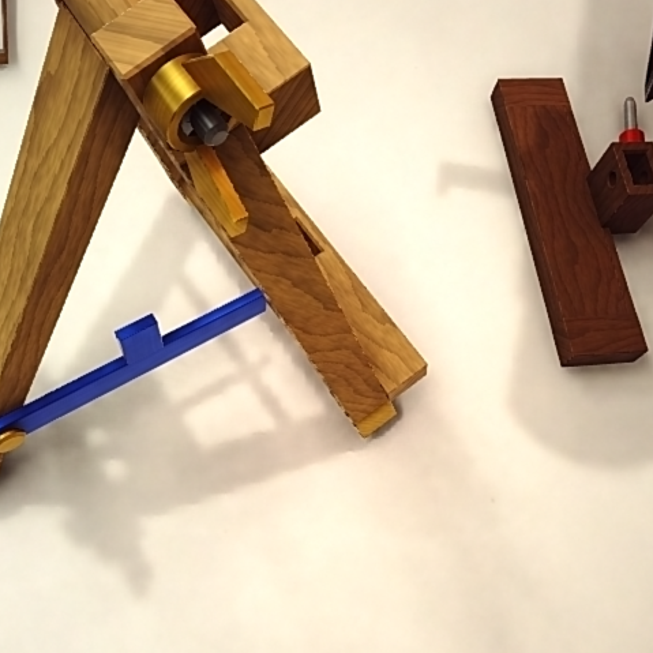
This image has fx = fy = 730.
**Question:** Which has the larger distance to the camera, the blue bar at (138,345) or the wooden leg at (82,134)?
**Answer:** blue bar

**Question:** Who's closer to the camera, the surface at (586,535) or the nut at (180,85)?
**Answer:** nut at (180,85)

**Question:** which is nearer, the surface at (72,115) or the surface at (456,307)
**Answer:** surface at (72,115)

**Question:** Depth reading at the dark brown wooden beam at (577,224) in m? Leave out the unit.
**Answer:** 0.334

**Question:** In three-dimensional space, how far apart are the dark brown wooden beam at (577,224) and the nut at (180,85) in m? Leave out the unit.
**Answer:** 0.249

